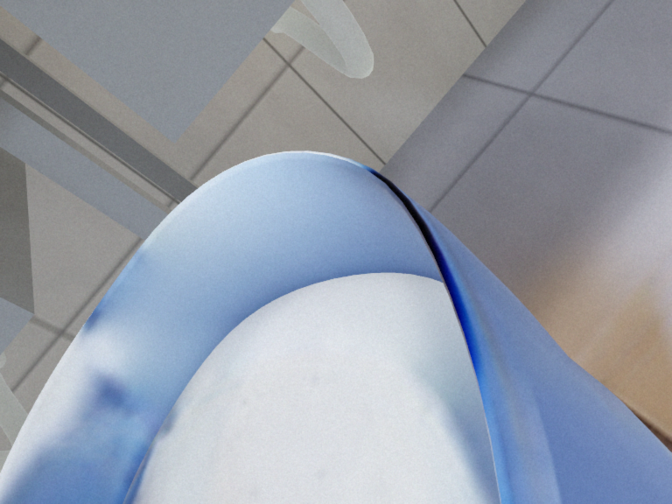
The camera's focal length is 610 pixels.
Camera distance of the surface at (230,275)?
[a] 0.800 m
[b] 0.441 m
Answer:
b
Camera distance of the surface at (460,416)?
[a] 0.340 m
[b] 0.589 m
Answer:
a
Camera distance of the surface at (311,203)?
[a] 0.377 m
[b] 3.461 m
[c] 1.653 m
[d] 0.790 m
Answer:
a
